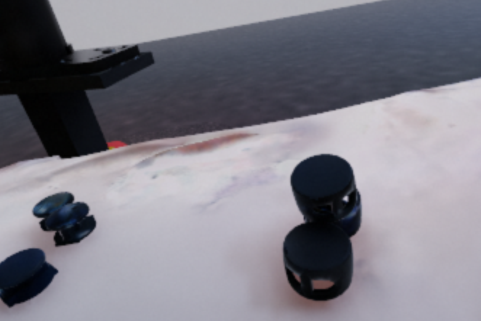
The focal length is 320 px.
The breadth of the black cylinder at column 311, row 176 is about 0.016m.
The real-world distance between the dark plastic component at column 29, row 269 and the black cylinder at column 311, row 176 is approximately 0.078m.
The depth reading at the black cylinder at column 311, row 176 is 0.083m.
